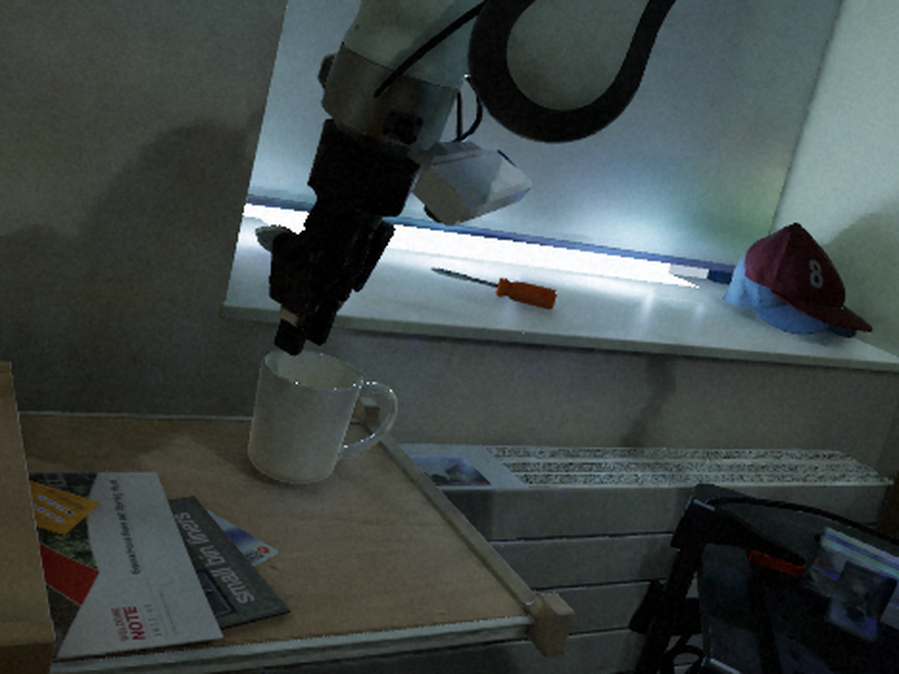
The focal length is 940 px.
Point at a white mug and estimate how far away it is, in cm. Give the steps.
Location: (294, 425)
Opposite edges: (254, 409), (387, 430)
Apparent size = √((387 − 254)² + (430 − 409)²) = 135 px
Actual size ≈ 12.4 cm
Distance from the camera = focal length × actual size ÷ apparent size = 940 × 12.4 ÷ 135 = 86.3 cm
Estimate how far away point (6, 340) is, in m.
0.942
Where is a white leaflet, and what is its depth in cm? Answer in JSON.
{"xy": [139, 603], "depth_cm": 61.3}
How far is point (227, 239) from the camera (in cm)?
101.9
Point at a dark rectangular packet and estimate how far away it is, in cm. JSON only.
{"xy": [231, 586], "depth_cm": 65.9}
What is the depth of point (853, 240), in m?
1.769
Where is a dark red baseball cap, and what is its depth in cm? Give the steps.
Location: (817, 281)
Opposite edges: (760, 238), (852, 330)
Apparent size = √((852 − 760)² + (330 − 238)²) = 130 px
Actual size ≈ 23.7 cm
Distance from the camera = focal length × actual size ÷ apparent size = 940 × 23.7 ÷ 130 = 171.4 cm
